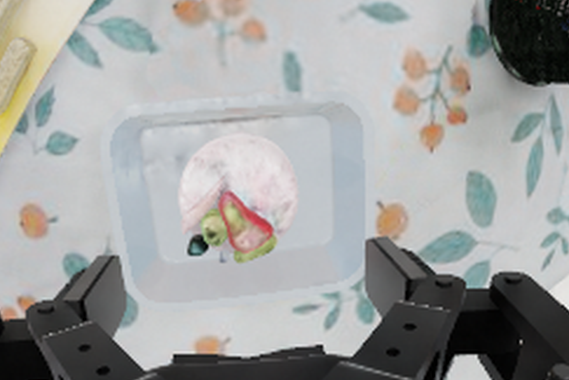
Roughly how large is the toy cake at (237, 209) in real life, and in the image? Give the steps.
True size ≈ 7.1 cm
Endpoints: (237, 131), (237, 262)
Size in pixels = 262 - 131 = 131 px
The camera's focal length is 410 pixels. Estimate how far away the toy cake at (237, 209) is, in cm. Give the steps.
Distance = focal length · true size / size in pixels = 410 · 7.1 / 131 = 22.2 cm
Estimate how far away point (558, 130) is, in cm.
25.5
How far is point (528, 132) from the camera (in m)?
0.26
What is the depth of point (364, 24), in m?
0.24
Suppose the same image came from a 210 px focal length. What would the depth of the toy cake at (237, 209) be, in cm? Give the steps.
Distance = focal length · true size / size in pixels = 210 · 7.1 / 131 = 11.4 cm
